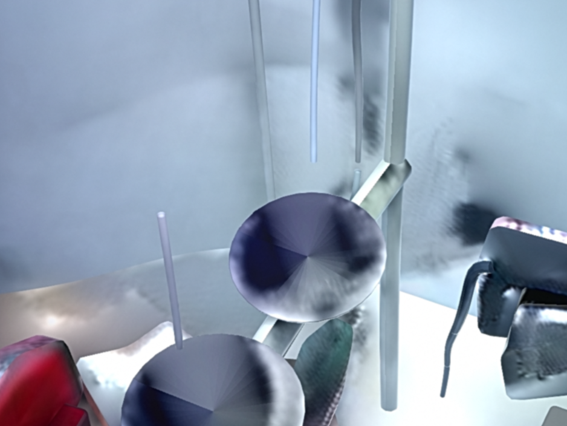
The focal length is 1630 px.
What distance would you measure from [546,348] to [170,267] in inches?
14.83

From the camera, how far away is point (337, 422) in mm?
1359

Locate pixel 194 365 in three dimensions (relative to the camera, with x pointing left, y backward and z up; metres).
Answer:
(0.056, -1.038, -0.097)

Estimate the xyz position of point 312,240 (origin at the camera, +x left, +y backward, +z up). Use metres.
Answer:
(-0.019, -1.104, -0.019)

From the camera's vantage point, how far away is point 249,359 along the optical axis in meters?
1.038

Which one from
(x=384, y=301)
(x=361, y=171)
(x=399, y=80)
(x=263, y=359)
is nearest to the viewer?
(x=263, y=359)

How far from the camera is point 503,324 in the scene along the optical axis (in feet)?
3.896

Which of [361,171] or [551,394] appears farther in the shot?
[361,171]

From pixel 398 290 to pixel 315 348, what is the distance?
11.8 centimetres

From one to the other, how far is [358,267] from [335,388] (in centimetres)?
27.9

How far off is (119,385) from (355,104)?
1.023ft

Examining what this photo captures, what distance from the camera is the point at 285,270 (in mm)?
1091

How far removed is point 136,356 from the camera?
1.398 m

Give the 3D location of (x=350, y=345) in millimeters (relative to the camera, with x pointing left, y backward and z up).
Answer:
(-56, -1380, -112)

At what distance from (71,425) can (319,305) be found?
0.343 meters

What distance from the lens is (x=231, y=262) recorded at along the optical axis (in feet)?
3.598

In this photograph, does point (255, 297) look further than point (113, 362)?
No

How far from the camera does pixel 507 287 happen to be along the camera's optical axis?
116.1 cm

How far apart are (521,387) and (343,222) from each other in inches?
7.59

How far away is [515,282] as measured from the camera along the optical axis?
1.155 metres

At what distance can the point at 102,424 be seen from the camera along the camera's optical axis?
4.526 ft

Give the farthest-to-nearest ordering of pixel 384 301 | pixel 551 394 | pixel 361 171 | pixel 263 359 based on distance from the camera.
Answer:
pixel 361 171 → pixel 384 301 → pixel 551 394 → pixel 263 359

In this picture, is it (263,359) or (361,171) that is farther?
(361,171)
